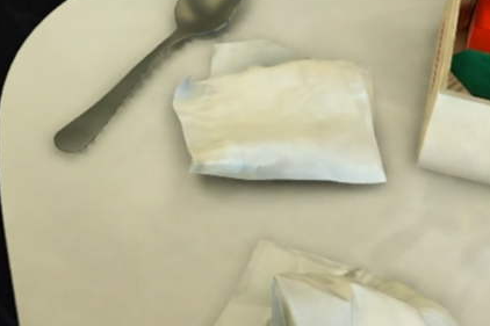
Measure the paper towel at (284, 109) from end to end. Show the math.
Physical size ≈ 11.6 cm
Edges: (174, 106), (373, 113)
Apparent size = √((373 - 174)² + (113 - 106)²) = 199 px
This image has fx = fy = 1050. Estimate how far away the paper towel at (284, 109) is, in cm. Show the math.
Depth = focal length × physical size / apparent size = 1050 × 11.6 / 199 = 61.2 cm
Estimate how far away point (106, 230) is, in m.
0.557
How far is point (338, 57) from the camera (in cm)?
67.1
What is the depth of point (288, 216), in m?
0.576
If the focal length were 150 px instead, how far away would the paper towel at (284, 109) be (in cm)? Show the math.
Depth = focal length × physical size / apparent size = 150 × 11.6 / 199 = 8.7 cm
